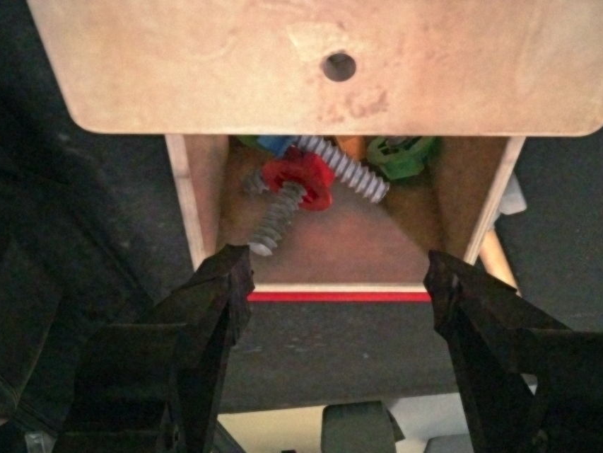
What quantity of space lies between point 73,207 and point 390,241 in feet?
0.54

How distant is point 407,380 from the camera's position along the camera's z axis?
0.52 meters

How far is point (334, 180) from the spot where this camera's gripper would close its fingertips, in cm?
8.5

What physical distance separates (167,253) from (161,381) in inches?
10.69

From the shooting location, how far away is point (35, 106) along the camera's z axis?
28.4 cm

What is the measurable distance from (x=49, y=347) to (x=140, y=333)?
32.4 cm

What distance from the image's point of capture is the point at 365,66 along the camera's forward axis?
140mm

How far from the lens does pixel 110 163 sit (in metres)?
0.31

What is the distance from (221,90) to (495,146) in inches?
3.70

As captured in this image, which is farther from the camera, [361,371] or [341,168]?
[361,371]

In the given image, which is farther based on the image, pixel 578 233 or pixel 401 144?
pixel 578 233

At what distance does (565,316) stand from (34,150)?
395 millimetres

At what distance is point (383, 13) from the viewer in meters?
0.13

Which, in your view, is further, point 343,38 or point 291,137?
point 291,137

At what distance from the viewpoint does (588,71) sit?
14.1 cm

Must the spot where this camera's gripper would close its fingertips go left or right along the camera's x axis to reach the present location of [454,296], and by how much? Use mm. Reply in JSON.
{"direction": "right", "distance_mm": 32}

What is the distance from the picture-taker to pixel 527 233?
361 millimetres

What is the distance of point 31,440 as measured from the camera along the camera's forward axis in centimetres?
57.4

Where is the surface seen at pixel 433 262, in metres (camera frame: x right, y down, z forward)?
(0.043, 0.012, 0.179)

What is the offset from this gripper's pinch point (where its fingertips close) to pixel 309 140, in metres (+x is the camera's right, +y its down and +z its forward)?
(-0.009, -0.048, 0.047)

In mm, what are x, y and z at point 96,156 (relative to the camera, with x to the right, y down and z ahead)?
(-115, -39, 310)

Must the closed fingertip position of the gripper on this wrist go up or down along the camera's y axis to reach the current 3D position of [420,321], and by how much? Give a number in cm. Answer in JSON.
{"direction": "down", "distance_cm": 6.5}

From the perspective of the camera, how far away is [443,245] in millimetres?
244

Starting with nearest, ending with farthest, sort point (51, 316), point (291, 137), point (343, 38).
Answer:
point (343, 38) → point (291, 137) → point (51, 316)

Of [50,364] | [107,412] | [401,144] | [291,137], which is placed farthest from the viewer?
[50,364]

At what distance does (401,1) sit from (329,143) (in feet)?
0.38

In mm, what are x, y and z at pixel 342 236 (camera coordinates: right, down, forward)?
(18, 5, 247)
